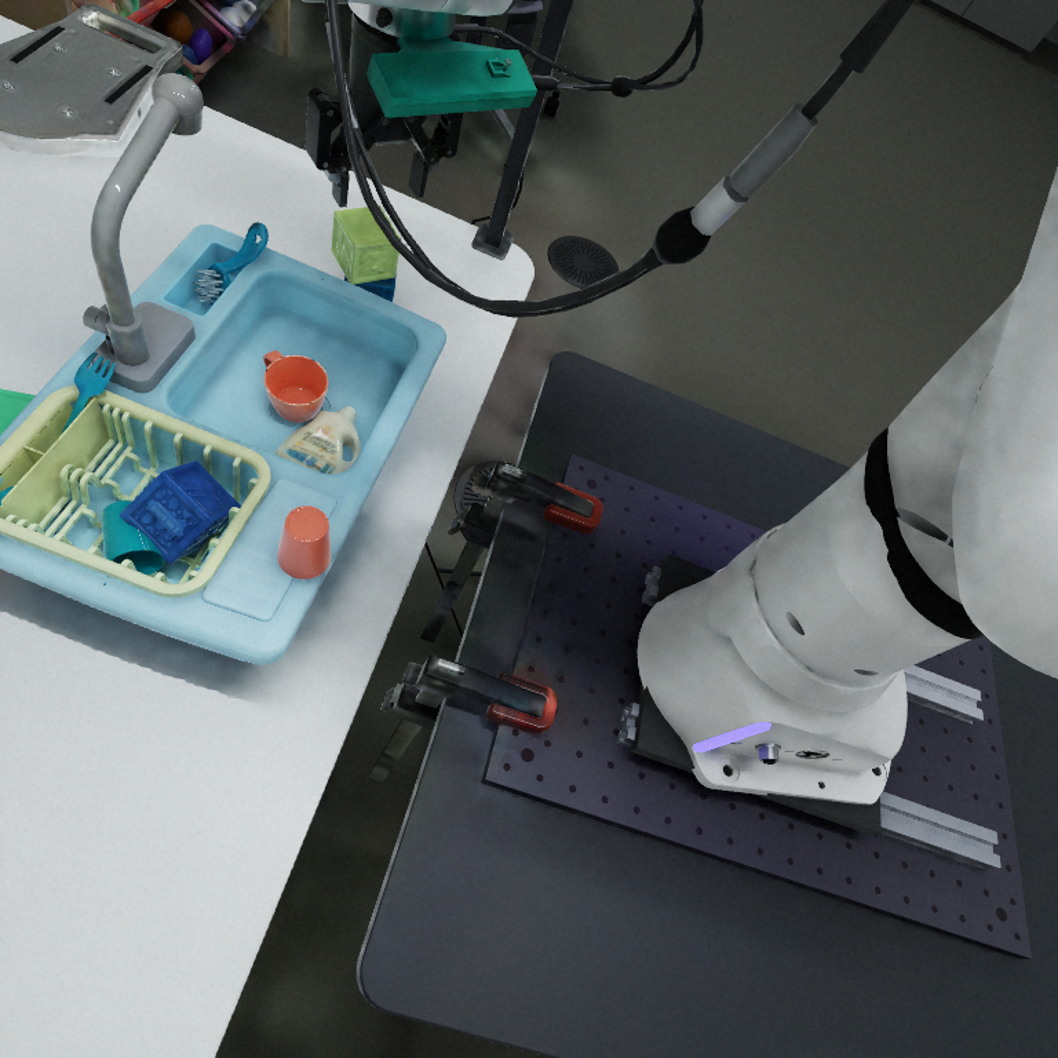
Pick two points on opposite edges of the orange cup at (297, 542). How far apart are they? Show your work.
Actual span ≈ 3.6 cm
Opposite edges: (279, 542), (330, 542)
Apparent span = 330 − 279 = 51 px
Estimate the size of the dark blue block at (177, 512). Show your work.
Actual span ≈ 7.0 cm
Opposite edges: (151, 539), (213, 478)
Apparent span = √((213 − 151)² + (539 − 478)²) = 87 px
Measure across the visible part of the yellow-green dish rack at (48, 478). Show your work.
Actual span ≈ 18.3 cm
Opposite edges: (4, 442), (238, 536)
Apparent span = √((238 − 4)² + (536 − 442)²) = 252 px
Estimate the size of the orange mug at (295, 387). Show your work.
Actual span ≈ 6.4 cm
Opposite edges: (295, 355), (295, 422)
Apparent span = 422 − 355 = 67 px
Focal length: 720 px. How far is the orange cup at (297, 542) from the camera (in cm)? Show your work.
Distance = focal length × actual span ÷ apparent span = 720 × 3.6 ÷ 51 = 50.8 cm
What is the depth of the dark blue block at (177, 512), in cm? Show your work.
Distance = focal length × actual span ÷ apparent span = 720 × 7.0 ÷ 87 = 57.9 cm
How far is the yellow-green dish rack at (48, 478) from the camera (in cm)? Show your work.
Distance = focal length × actual span ÷ apparent span = 720 × 18.3 ÷ 252 = 52.3 cm
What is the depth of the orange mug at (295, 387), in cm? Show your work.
Distance = focal length × actual span ÷ apparent span = 720 × 6.4 ÷ 67 = 68.8 cm
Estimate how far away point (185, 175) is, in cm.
86.4
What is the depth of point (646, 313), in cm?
201.4
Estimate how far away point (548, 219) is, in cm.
208.7
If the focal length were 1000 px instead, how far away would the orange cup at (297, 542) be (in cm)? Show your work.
Distance = focal length × actual span ÷ apparent span = 1000 × 3.6 ÷ 51 = 70.6 cm
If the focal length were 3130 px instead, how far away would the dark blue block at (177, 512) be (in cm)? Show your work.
Distance = focal length × actual span ÷ apparent span = 3130 × 7.0 ÷ 87 = 251.8 cm
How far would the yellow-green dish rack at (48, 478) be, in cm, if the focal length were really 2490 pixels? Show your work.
Distance = focal length × actual span ÷ apparent span = 2490 × 18.3 ÷ 252 = 180.8 cm
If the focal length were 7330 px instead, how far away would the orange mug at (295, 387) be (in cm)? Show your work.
Distance = focal length × actual span ÷ apparent span = 7330 × 6.4 ÷ 67 = 700.2 cm
